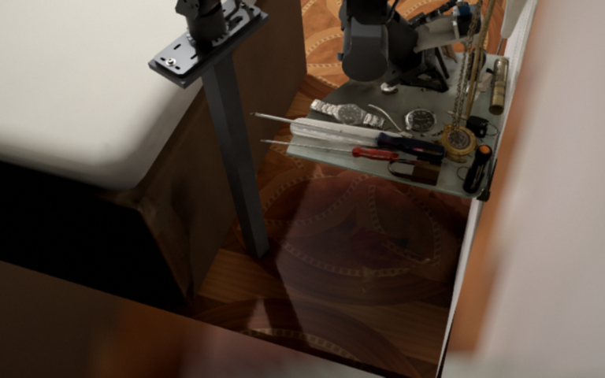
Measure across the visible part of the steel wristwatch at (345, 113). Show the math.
Actual size ≈ 11.6 cm
Opposite edges: (308, 107), (384, 120)
Size in the image = √((384 − 308)² + (120 − 107)²) = 77 px
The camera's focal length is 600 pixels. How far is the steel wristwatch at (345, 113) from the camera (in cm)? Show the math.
Depth = focal length × actual size / size in the image = 600 × 11.6 / 77 = 90.4 cm
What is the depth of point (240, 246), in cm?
163.3
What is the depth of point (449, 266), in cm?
154.4
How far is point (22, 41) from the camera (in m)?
1.344
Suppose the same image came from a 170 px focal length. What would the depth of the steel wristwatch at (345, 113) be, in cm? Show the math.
Depth = focal length × actual size / size in the image = 170 × 11.6 / 77 = 25.6 cm
